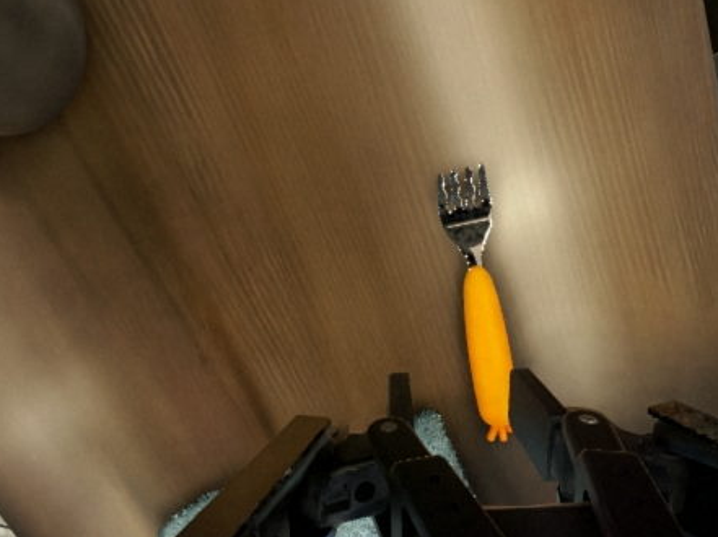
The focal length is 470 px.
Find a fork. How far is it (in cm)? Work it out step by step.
Position in the image: (466, 228)
Edges: (465, 210), (494, 439)
Size in pixels = sqrt((494 - 465)^2 + (439 - 210)^2) = 231 px
Physical size: about 12.6 cm
Depth = focal length * physical size / size in pixels = 470 * 12.6 / 231 = 25.6 cm
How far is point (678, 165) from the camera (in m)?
0.239
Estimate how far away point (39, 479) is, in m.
0.267
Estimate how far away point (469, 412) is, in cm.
27.0
